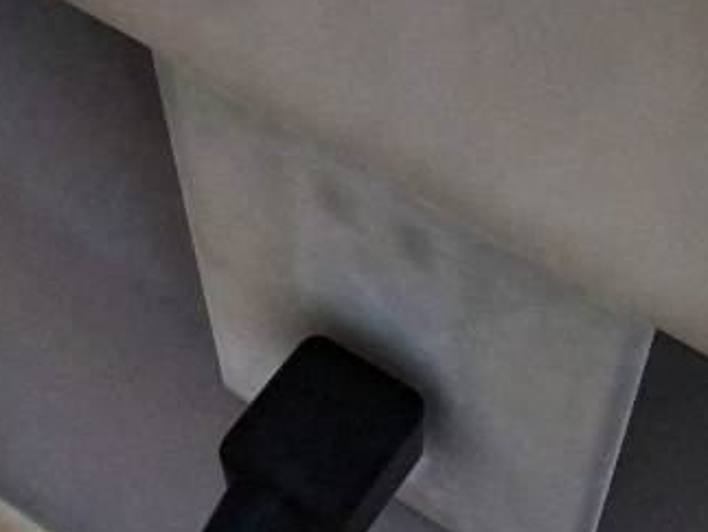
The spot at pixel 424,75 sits 154mm from the camera.
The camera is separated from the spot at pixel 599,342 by 196mm.
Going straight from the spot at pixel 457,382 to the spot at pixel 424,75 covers 85mm.
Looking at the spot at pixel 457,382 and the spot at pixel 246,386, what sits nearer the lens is the spot at pixel 457,382.
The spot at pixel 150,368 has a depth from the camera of 337mm.
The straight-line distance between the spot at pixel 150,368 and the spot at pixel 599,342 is 161mm.
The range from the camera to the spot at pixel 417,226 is 202mm.
